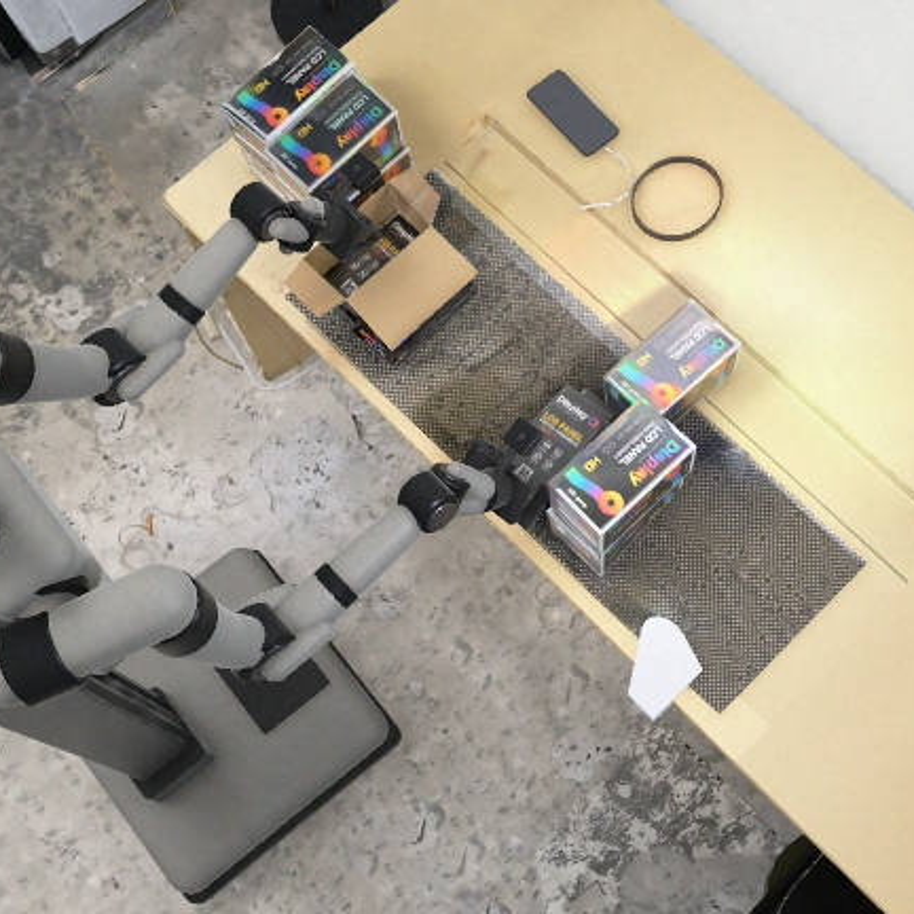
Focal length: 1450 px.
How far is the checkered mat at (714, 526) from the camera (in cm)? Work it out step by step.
Actual size ~ 31.4 cm
Endpoints: (622, 623), (767, 472)
Apparent size = sqrt((767 - 622)**2 + (623 - 472)**2) = 209 px
Distance = focal length * actual size / apparent size = 1450 * 31.4 / 209 = 217.8 cm
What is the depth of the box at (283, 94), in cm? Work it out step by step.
Actual size ~ 20.6 cm
Endpoints: (239, 143), (331, 44)
Apparent size = sqrt((331 - 239)**2 + (143 - 44)**2) = 135 px
Distance = focal length * actual size / apparent size = 1450 * 20.6 / 135 = 221.3 cm
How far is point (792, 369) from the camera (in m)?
2.197
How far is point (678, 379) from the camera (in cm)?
208.4
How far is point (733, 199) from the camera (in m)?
2.293
